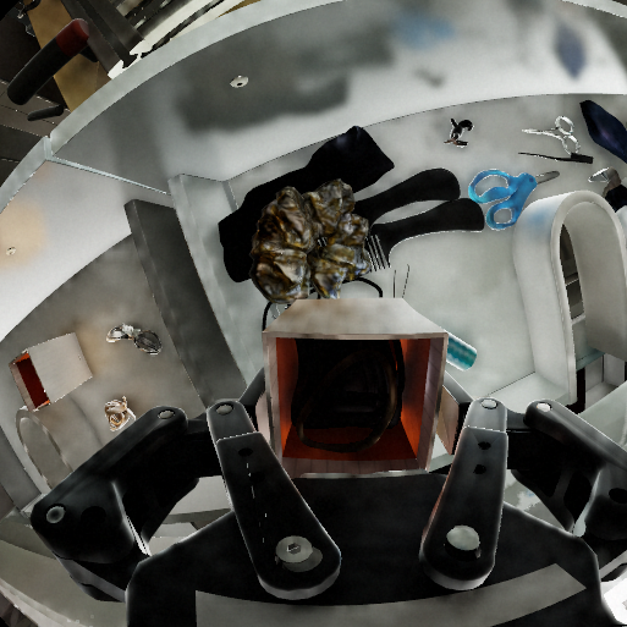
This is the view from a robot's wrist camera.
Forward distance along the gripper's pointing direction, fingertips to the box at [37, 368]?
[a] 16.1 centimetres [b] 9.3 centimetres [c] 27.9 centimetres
b
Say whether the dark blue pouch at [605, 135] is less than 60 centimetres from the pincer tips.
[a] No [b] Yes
b
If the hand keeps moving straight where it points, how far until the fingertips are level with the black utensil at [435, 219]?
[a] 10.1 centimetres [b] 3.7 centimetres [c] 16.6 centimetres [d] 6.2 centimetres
c
